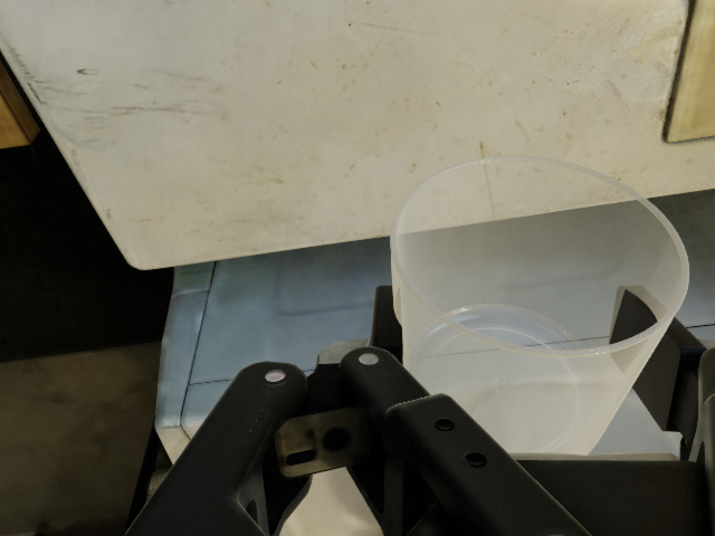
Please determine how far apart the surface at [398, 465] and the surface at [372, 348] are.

Approximately 3.0 centimeters

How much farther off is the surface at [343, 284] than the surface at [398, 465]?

Approximately 46.1 centimeters

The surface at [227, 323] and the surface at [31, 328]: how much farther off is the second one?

Approximately 132.1 centimeters

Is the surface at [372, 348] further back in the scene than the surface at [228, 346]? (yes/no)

No

